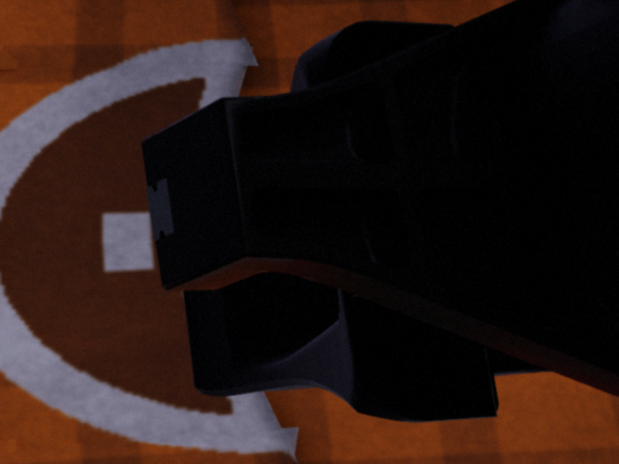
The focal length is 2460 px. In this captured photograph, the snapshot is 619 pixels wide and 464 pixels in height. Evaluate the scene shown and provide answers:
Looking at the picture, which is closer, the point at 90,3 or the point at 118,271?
the point at 118,271

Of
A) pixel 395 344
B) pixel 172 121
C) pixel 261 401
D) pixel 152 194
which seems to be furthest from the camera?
pixel 172 121

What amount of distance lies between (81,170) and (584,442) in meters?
0.158

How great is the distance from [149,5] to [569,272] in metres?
0.402

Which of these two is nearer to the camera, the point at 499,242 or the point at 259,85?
the point at 499,242

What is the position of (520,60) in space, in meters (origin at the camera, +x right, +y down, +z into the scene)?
(0.028, -0.023, 0.326)

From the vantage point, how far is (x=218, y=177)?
29.8 cm

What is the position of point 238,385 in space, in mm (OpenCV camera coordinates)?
(-11, 24, 381)

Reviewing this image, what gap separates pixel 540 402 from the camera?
0.596m

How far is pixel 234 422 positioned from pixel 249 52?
0.146 m

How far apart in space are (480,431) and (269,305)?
0.722 ft

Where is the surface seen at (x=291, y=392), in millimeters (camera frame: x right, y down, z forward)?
(-4, 39, 597)

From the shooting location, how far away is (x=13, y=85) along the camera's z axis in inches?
26.73

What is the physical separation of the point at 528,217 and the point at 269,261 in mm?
40

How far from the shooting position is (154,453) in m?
0.568

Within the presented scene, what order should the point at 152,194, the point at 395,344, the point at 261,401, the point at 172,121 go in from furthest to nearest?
the point at 172,121 → the point at 261,401 → the point at 395,344 → the point at 152,194

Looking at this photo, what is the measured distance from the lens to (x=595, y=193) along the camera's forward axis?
0.309 meters

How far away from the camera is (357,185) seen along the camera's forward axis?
30.6cm

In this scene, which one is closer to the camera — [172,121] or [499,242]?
[499,242]

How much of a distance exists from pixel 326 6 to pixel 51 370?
0.577ft

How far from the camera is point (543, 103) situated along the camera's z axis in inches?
12.49

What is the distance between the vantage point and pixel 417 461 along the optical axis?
0.580 meters

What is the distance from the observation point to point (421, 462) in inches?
22.81
